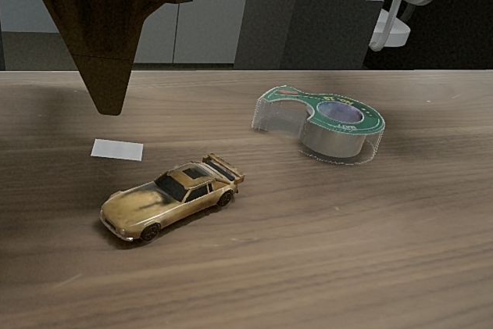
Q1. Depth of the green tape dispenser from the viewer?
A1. 32.6 centimetres.

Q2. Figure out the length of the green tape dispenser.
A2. 8.1 centimetres.

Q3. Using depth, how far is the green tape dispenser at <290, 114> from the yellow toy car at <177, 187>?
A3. 11.9 centimetres.

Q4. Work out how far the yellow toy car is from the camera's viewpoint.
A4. 24.6 centimetres.

